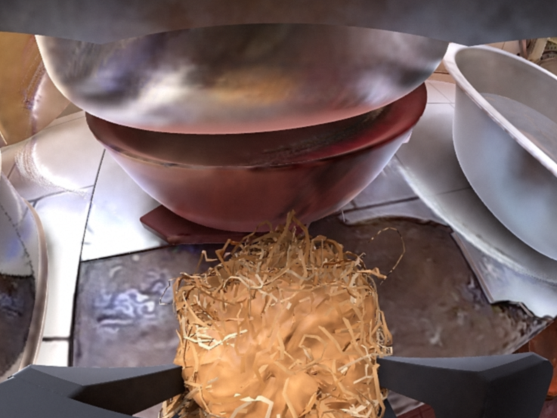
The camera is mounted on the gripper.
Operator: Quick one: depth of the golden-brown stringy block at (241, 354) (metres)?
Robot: It's roughly 0.083 meters from the lens.
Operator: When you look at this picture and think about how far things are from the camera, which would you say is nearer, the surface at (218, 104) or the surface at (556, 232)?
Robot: I'd say the surface at (218, 104).
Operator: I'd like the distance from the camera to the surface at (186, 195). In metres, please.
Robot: It's roughly 0.155 meters from the lens.
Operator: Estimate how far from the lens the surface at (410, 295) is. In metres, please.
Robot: About 0.190 meters.
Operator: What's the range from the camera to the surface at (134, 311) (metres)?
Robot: The depth is 0.181 meters.
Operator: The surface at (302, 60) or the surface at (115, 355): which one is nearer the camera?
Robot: Going with the surface at (302, 60).
